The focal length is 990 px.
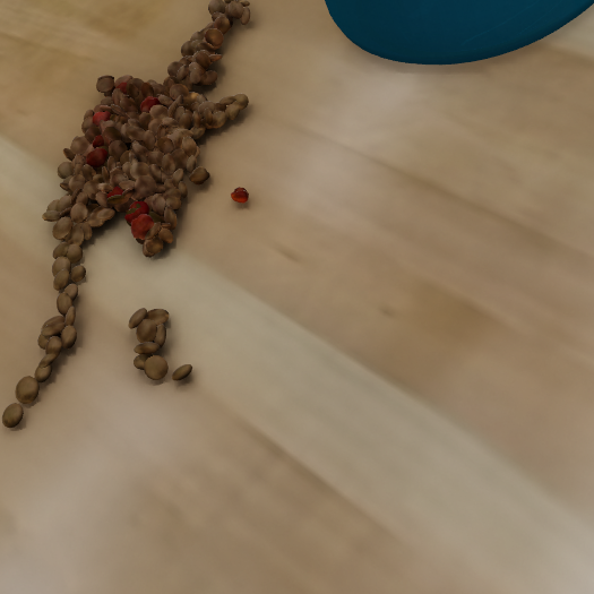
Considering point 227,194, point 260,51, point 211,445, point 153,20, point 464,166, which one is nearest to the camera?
point 211,445

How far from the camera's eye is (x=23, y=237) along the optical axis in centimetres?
29.6

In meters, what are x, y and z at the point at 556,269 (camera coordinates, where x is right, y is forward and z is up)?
(0.059, 0.228, 0.006)

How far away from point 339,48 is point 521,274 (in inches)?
4.21

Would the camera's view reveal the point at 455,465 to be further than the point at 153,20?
No

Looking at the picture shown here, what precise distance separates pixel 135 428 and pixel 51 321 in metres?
0.045

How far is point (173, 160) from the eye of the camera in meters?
0.282

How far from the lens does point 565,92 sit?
260mm

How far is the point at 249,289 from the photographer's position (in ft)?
0.835

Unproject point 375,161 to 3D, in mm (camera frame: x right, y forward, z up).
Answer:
(21, 267, 37)

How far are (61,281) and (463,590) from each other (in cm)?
14.0

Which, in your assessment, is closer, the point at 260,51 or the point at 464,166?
the point at 464,166

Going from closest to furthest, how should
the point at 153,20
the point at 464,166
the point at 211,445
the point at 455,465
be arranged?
1. the point at 455,465
2. the point at 211,445
3. the point at 464,166
4. the point at 153,20

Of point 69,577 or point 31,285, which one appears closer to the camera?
point 69,577

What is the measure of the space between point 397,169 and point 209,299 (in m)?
0.061

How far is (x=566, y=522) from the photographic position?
0.194 meters

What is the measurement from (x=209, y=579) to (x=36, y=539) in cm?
4.7

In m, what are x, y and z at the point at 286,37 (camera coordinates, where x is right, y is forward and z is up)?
(-0.003, 0.312, 0.083)

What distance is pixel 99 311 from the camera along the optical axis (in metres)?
0.267

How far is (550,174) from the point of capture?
24.5 centimetres

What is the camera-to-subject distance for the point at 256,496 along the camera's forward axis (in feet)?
0.716

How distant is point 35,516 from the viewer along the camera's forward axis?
0.767ft

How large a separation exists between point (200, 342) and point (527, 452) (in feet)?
0.283
